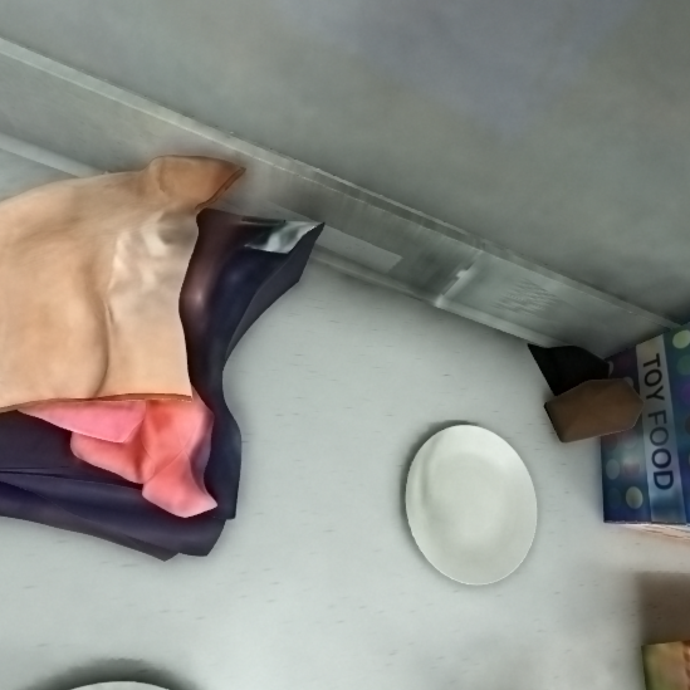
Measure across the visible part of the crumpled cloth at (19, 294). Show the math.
Physical size ≈ 15.1 cm
Edge pixels: (12, 196), (28, 407)
Size in the image = √((28 − 12)² + (407 − 196)²) = 212 px
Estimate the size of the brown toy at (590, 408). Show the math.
Physical size ≈ 9.7 cm
Edge pixels: (549, 418), (640, 397)
Size in the image = √((640 − 549)² + (418 − 397)²) = 93 px
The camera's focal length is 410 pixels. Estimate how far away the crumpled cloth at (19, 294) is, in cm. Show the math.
Depth = focal length × physical size / size in the image = 410 × 15.1 / 212 = 29.2 cm
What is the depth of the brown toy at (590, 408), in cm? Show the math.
Depth = focal length × physical size / size in the image = 410 × 9.7 / 93 = 42.8 cm
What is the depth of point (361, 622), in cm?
33.5
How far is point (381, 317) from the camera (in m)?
0.450
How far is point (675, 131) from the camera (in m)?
0.282
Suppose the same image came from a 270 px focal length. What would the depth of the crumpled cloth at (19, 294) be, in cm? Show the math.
Depth = focal length × physical size / size in the image = 270 × 15.1 / 212 = 19.2 cm
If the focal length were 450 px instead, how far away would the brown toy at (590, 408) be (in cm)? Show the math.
Depth = focal length × physical size / size in the image = 450 × 9.7 / 93 = 46.9 cm
